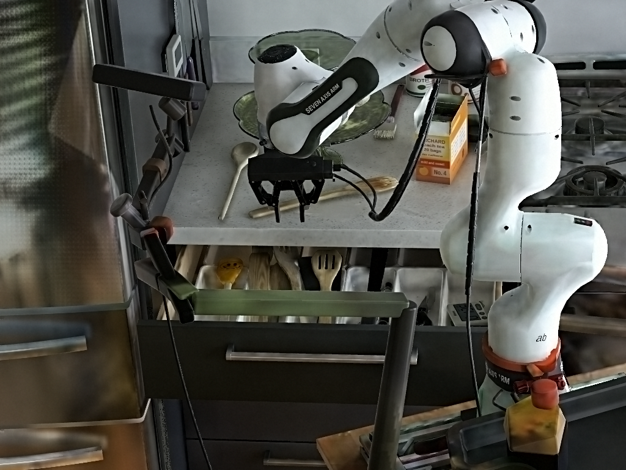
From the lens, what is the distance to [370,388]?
116.40 inches

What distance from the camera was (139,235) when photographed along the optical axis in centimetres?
233.2

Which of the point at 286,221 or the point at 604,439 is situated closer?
the point at 604,439

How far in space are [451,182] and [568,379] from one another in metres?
0.495

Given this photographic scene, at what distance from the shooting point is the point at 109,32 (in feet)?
9.161

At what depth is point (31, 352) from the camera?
298.1 cm

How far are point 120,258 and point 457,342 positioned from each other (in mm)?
607

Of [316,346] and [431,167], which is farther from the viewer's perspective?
[431,167]

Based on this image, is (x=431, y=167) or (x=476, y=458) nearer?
(x=476, y=458)

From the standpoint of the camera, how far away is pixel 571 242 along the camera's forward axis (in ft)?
8.302

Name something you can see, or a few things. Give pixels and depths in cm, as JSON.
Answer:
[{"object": "wooden utensil", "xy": [326, 281], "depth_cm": 313.2}]

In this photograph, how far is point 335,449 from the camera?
2802 mm

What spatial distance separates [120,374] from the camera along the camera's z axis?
306.2cm

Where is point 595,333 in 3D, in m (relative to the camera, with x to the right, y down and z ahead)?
(0.514, 0.180, 3.051)

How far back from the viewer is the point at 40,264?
2939mm

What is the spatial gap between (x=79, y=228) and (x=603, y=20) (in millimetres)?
1273

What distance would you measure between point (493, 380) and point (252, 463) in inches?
35.06

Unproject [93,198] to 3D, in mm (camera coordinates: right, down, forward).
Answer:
(-377, -62, 2874)
